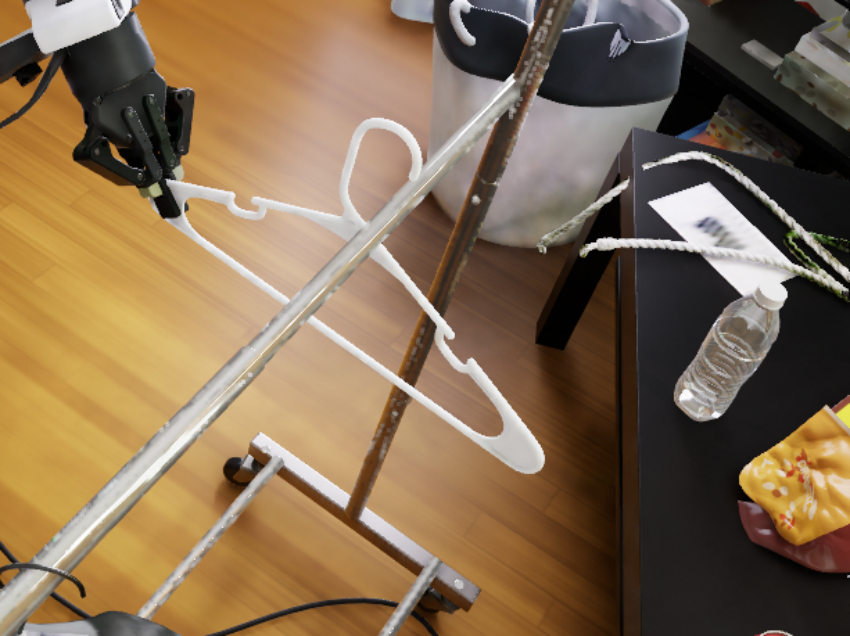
### Is the rope at [814, 268] nearer the camera than the white coat hanger at [531, 459], or is it the reverse? Answer in a sentence.
The white coat hanger is closest.

### Find the true width of the clear water bottle. Tell me briefly.
The clear water bottle: about 0.06 m.

### which is deeper the clear water bottle or the paper card at [709, 223]
Answer in a sentence.
That's the paper card.

